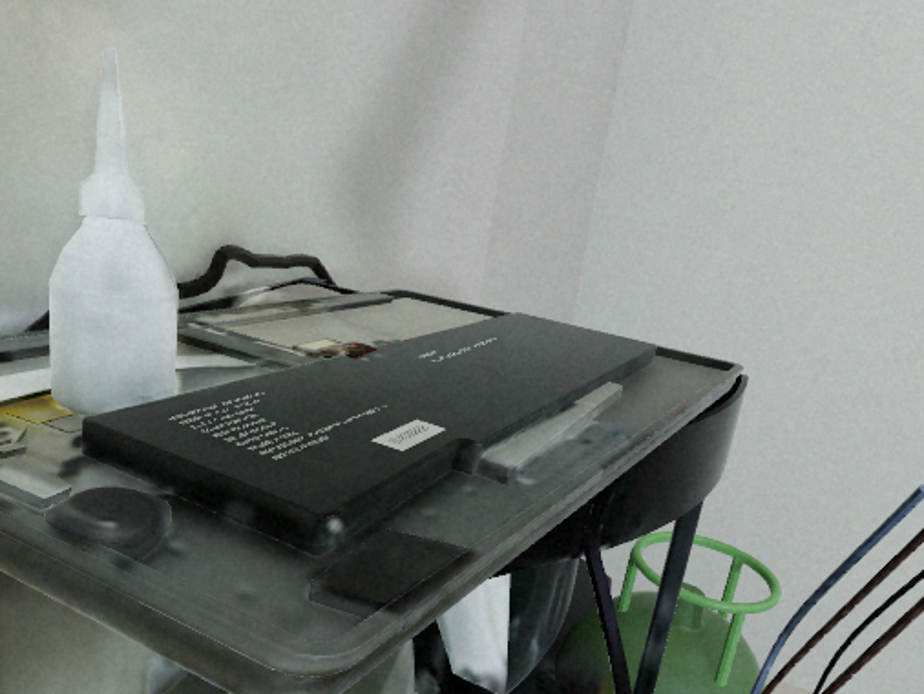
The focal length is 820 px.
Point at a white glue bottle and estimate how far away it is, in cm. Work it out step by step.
Position in the image: (136, 331)
Endpoints: (49, 315), (176, 315)
Size in the image = 176 - 49 = 127 px
Real size ≈ 3.3 cm
Distance from the camera = focal length * real size / size in the image = 820 * 3.3 / 127 = 21.3 cm
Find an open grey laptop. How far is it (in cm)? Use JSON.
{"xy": [395, 510], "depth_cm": 19.3}
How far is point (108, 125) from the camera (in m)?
0.219
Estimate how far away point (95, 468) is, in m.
0.193
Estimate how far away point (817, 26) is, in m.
1.391
